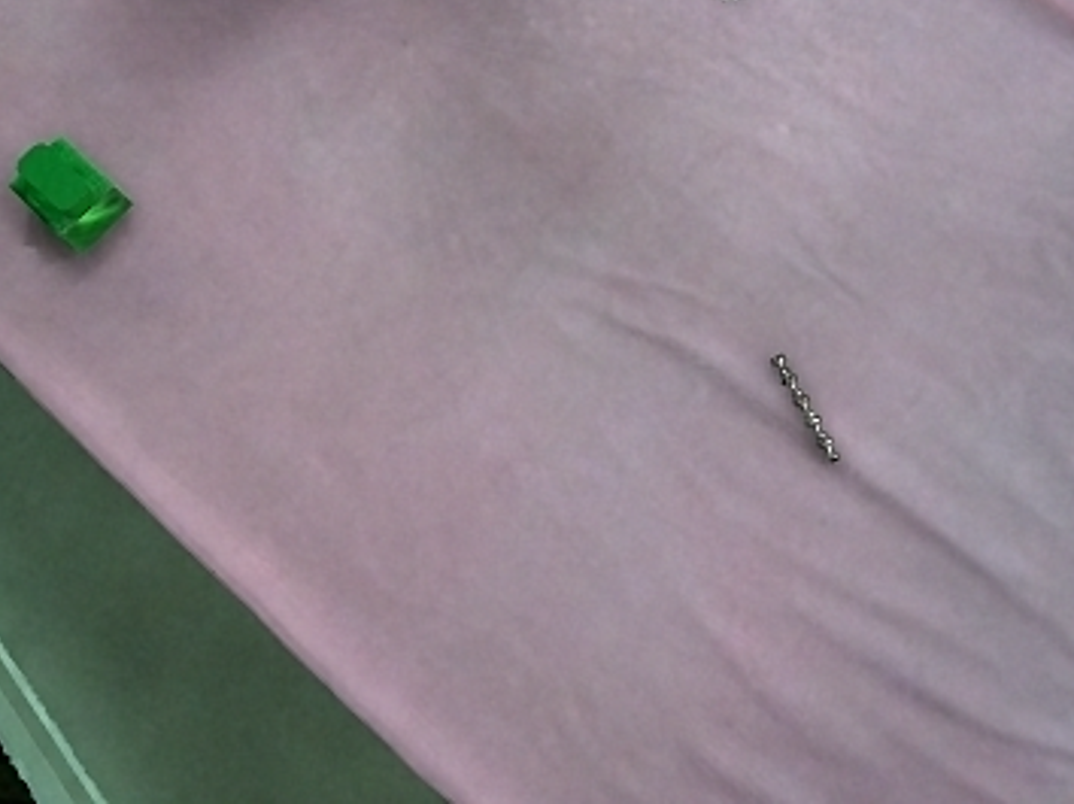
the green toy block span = 0.08 m
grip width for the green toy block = 0.05 m
